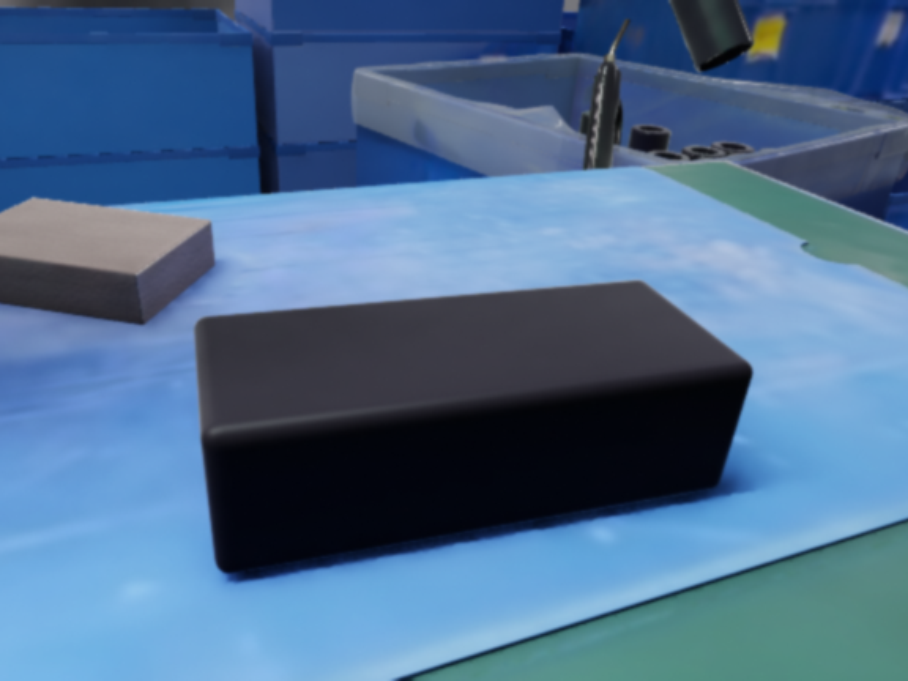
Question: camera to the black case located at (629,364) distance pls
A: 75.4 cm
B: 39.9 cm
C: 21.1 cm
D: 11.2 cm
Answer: C

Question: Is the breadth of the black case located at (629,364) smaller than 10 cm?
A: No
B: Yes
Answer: B

